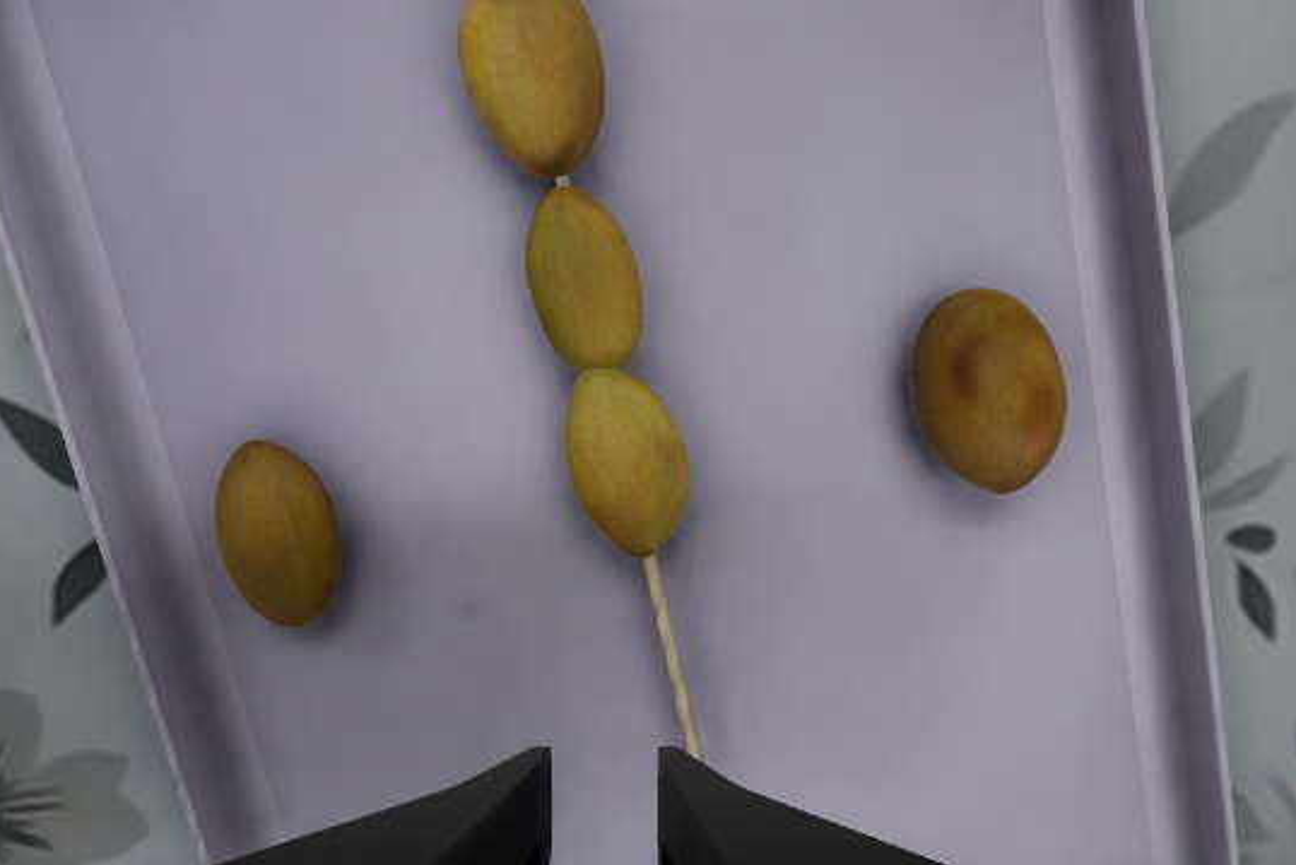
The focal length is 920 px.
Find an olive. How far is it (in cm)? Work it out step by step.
Pixel: (258, 509)
Edge pixels: (278, 443), (278, 624)
Apparent span = 624 − 443 = 181 px
Actual span ≈ 3.6 cm
Distance from the camera = focal length × actual span ÷ apparent span = 920 × 3.6 ÷ 181 = 18.3 cm
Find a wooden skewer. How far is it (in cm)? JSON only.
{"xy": [658, 605], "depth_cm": 18.9}
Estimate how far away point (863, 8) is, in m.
0.179
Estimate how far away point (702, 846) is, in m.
0.077
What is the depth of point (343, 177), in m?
0.184
